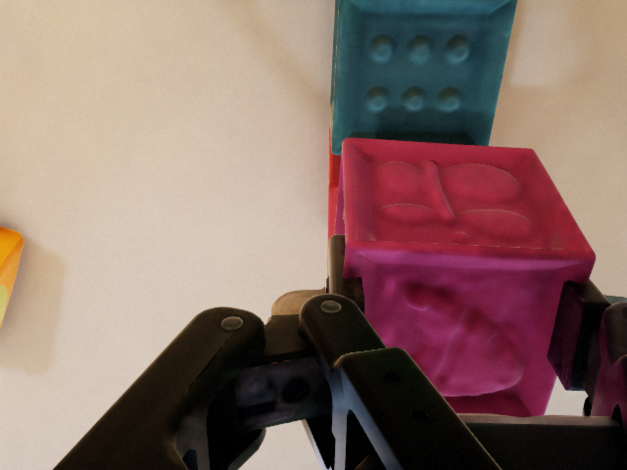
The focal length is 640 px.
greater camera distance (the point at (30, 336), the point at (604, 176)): the point at (30, 336)
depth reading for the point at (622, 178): 0.285 meters
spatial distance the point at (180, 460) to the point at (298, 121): 0.203 meters
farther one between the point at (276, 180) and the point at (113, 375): the point at (113, 375)
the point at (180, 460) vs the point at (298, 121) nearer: the point at (180, 460)
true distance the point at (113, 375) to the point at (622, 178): 0.277 meters
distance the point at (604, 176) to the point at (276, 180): 0.146 meters
